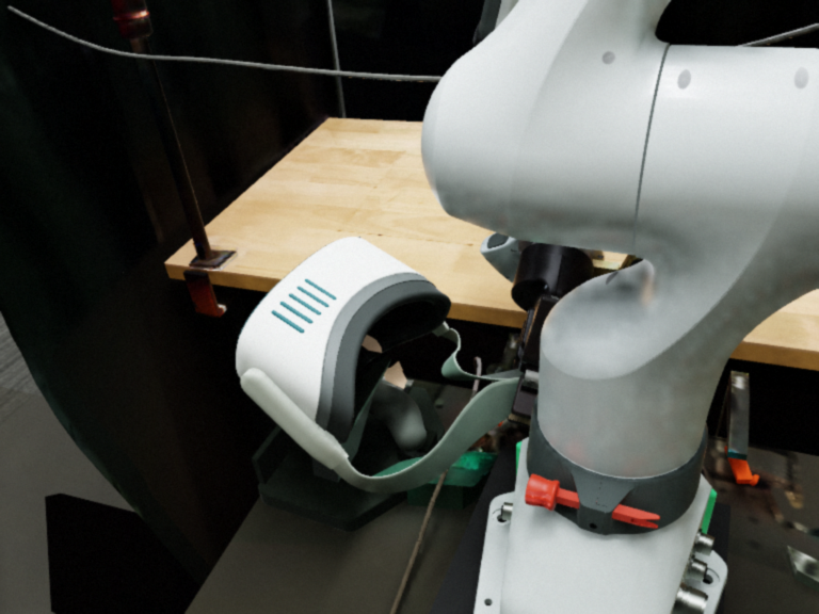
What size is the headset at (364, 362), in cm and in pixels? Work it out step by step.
Real size ≈ 21.5 cm
Edges: (281, 279), (459, 457)
Apparent size = √((459 - 281)² + (457 - 279)²) = 252 px
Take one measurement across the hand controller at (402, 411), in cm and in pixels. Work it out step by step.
Real size ≈ 3.7 cm
Edges: (387, 426), (414, 402)
Apparent size = √((414 - 387)² + (426 - 402)²) = 36 px
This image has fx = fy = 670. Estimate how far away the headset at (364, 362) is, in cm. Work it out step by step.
Distance = focal length · real size / apparent size = 670 · 21.5 / 252 = 57.2 cm
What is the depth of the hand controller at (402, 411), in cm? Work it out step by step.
Distance = focal length · real size / apparent size = 670 · 3.7 / 36 = 68.9 cm
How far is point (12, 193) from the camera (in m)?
0.77
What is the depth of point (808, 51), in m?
0.31
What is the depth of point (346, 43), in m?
1.77
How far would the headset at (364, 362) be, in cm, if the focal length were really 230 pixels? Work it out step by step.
Distance = focal length · real size / apparent size = 230 · 21.5 / 252 = 19.6 cm
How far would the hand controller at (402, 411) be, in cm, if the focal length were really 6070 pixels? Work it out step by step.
Distance = focal length · real size / apparent size = 6070 · 3.7 / 36 = 623.9 cm
